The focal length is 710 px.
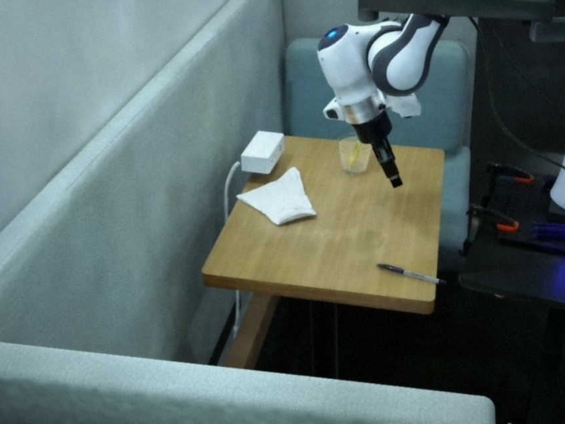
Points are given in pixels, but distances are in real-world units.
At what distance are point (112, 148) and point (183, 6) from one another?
590 millimetres

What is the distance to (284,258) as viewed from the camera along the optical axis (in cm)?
151.4

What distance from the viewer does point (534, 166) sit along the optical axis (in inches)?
67.85

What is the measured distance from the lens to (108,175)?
4.110 ft

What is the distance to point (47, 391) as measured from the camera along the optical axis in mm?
779

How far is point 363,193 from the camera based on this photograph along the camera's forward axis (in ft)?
5.68

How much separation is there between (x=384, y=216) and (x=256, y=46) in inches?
30.10

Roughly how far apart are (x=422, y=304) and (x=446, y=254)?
2.395 ft

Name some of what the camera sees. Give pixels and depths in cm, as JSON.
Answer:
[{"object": "white power strip box", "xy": [257, 153], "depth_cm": 173.5}, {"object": "pen", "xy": [414, 274], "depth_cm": 144.4}, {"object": "white cloth", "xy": [281, 192], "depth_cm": 172.6}]

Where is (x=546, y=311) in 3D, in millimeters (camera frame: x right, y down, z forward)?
(914, 345, 2457)

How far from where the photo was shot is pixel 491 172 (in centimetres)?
164.7

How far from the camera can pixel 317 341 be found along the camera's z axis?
1.92 metres

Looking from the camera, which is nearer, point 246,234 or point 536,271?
point 536,271

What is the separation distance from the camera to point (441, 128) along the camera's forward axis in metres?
2.37

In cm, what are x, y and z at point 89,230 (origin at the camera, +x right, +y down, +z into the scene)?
(-32.2, 3.0, 119.9)

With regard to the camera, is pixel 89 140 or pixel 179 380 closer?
pixel 179 380

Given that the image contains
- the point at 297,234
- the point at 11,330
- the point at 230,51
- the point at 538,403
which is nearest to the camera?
the point at 11,330

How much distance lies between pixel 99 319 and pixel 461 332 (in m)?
1.48
